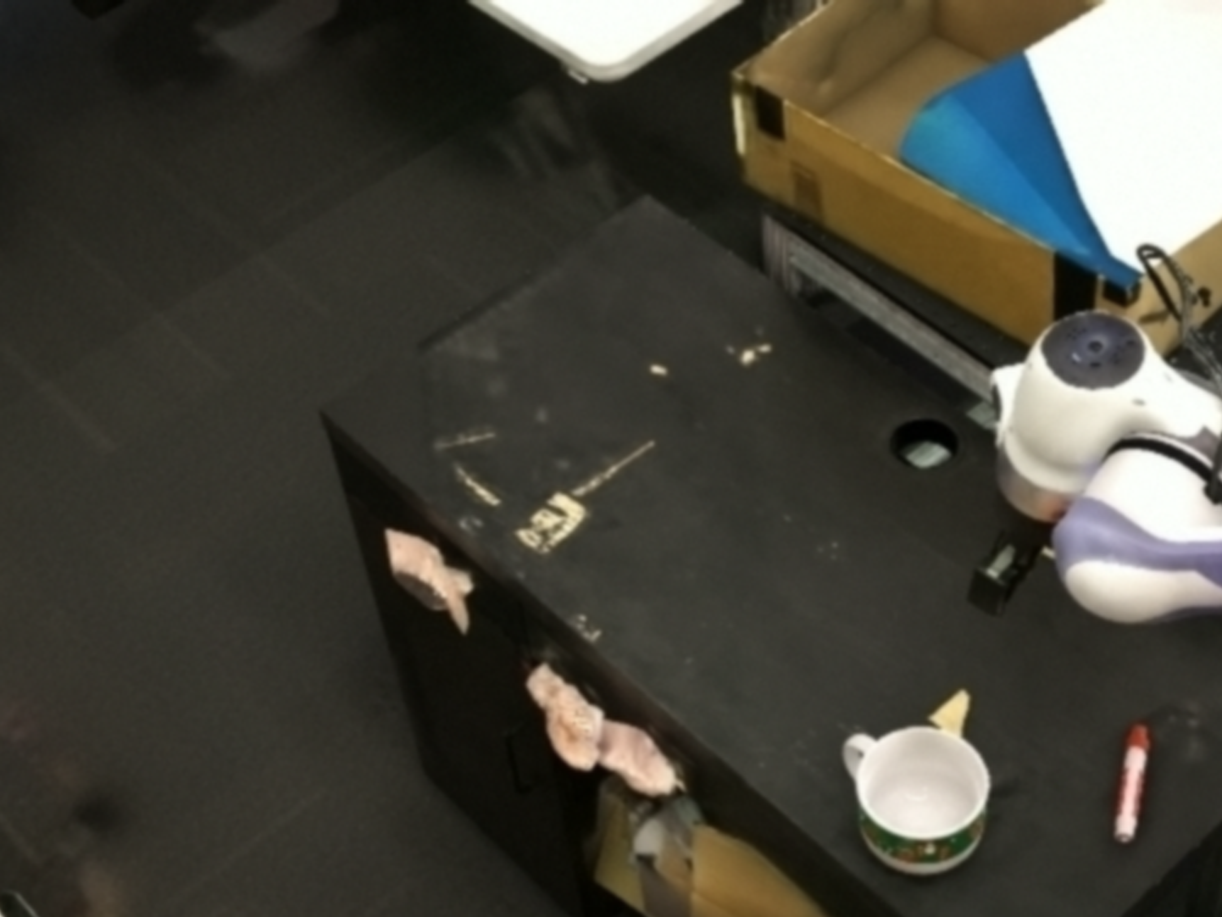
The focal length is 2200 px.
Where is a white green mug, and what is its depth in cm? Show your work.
Position in the image: (935, 798)
Edges: (910, 726), (929, 872)
Span in pixels = √((929 − 910)² + (872 − 726)²) = 147 px
Real span ≈ 13.3 cm
Distance from the camera = focal length × real span ÷ span in pixels = 2200 × 13.3 ÷ 147 = 199.0 cm
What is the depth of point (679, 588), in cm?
226.4
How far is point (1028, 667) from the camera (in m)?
2.168
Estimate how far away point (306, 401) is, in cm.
353.2
